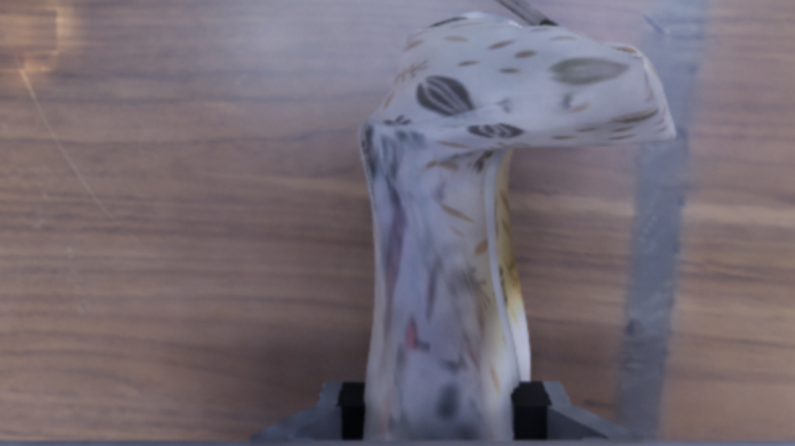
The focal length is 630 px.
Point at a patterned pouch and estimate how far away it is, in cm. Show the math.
Location: (440, 271)
Opposite edges: (365, 414), (571, 31)
Size in the image = √((571 − 365)² + (414 − 31)²) = 435 px
Physical size ≈ 9.9 cm
Distance from the camera = focal length × physical size / size in the image = 630 × 9.9 / 435 = 14.3 cm
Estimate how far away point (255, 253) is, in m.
0.25
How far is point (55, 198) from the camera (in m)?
0.25
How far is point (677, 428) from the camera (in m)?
0.26
